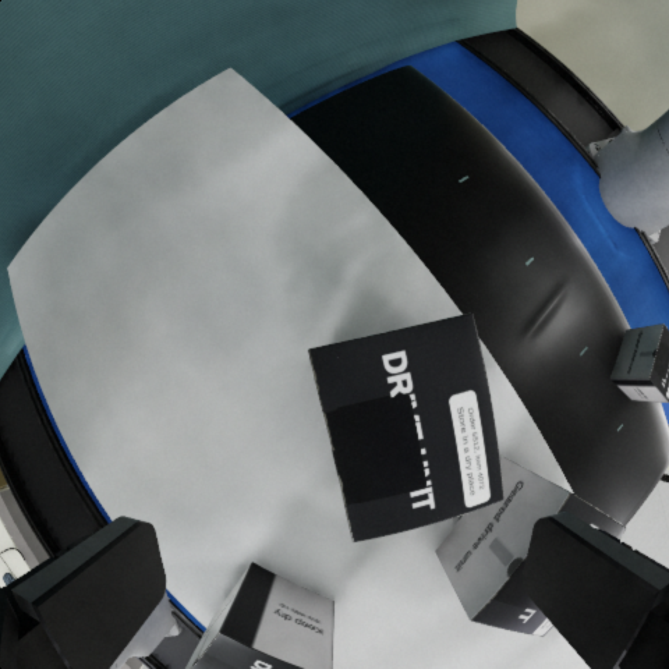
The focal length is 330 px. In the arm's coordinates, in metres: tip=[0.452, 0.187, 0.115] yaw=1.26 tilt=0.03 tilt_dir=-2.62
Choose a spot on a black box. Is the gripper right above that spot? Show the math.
Black box: at (383, 393)
Going straight down, the gripper lands at: (344, 467)
Error right in the picture ≈ 0.010 m
Error up in the picture ≈ 0.038 m
Picture right, in the arm's axes = (cos(yaw), sin(yaw)) = (cos(1.26), sin(1.26)) = (0.306, 0.952)
Picture up, in the arm's axes = (-sin(yaw), cos(yaw)) = (-0.952, 0.306)
Move = error right × picture right + error up × picture up = 0.010 × (0.306, 0.952) + 0.038 × (-0.952, 0.306) = (-0.033, 0.021) m
New position = tip + move = (0.452, 0.187) + (-0.033, 0.021) = (0.419, 0.208) m
Length of the move = √((-0.033)² + 0.021²) = 0.039 m
Lined up (within 0.02 m)? 0.039 ≥ 0.02, so no
